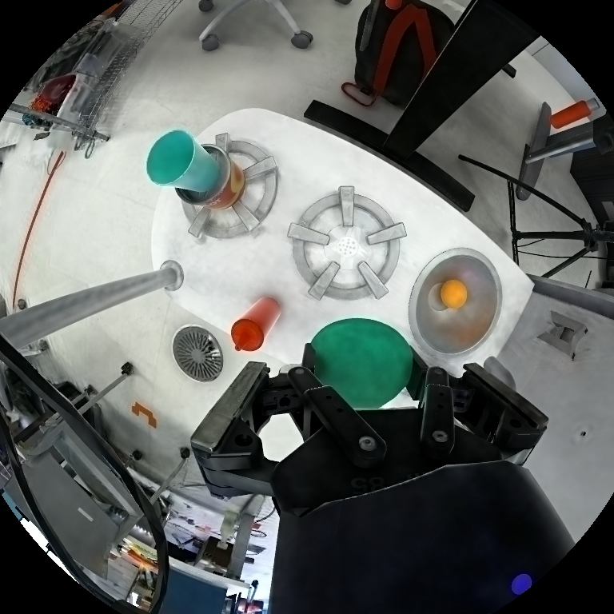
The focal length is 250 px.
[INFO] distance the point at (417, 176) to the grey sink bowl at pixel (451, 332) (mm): 539
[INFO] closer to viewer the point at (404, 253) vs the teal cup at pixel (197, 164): teal cup at pixel (197, 164)
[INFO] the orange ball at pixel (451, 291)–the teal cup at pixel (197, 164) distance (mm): 356
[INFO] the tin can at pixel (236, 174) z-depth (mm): 224
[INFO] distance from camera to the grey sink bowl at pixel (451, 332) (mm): 355
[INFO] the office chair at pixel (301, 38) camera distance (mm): 482
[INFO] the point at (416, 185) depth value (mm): 270
